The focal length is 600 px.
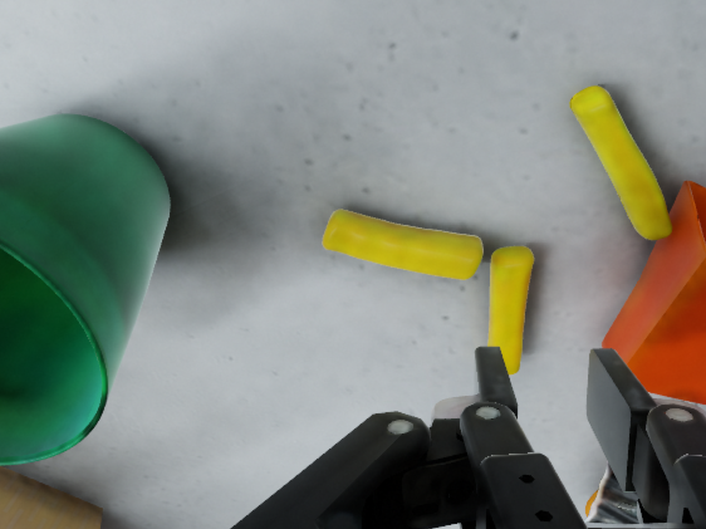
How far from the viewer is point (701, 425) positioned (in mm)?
111

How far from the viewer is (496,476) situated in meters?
0.093

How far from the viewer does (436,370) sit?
0.239 metres

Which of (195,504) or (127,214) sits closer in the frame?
(127,214)

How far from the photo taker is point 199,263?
22.3cm

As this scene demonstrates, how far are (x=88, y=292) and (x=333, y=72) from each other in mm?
91

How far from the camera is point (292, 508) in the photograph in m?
0.096

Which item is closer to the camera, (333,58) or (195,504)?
(333,58)

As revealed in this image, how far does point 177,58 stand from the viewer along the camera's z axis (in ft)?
0.600

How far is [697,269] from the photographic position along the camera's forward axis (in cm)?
16.0

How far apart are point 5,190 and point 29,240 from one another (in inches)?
0.61

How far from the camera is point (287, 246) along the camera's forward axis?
0.215 meters

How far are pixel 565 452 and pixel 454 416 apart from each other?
15.5 centimetres

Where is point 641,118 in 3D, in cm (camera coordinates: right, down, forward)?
(8.9, -4.5, 17.6)

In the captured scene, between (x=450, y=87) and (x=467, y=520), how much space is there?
120mm

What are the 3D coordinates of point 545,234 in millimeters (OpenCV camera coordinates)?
(67, -10, 201)
